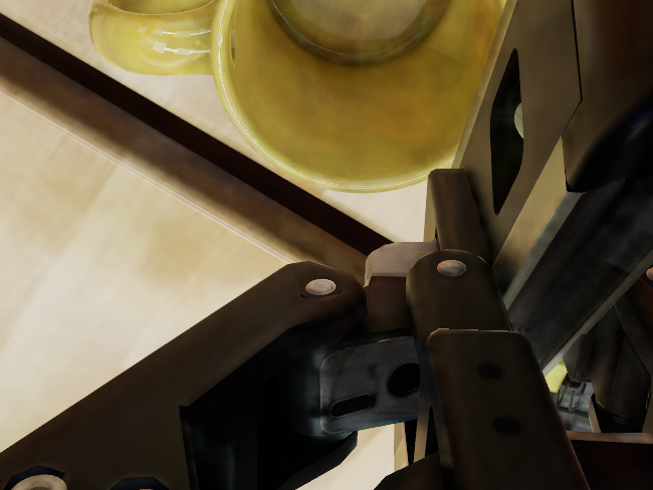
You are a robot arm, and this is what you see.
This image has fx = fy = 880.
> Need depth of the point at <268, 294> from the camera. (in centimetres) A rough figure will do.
12
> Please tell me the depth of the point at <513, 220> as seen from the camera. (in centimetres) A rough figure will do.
12
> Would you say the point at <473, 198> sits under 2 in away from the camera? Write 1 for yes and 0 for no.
0
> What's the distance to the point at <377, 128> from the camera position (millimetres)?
297
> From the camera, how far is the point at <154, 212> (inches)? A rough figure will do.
15
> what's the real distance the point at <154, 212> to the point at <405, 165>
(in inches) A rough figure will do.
6
